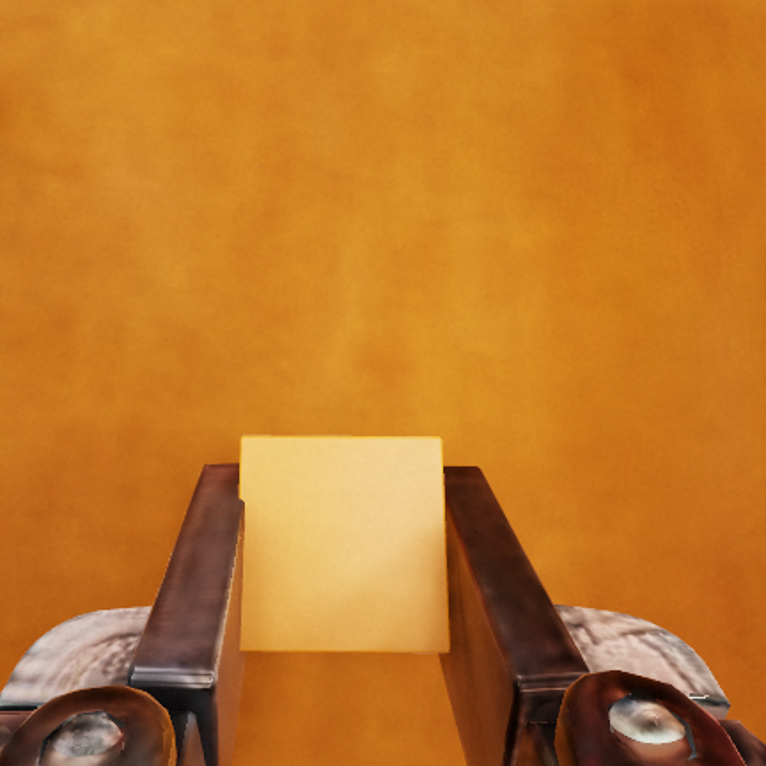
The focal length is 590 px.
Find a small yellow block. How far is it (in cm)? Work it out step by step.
Pixel: (362, 504)
Endpoints: (344, 436), (344, 652)
Apparent size = 652 - 436 = 216 px
True size ≈ 2.5 cm
Depth = focal length × true size / apparent size = 590 × 2.5 / 216 = 6.8 cm
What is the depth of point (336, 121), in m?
0.16
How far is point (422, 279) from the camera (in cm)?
15.2
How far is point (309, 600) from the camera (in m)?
0.07
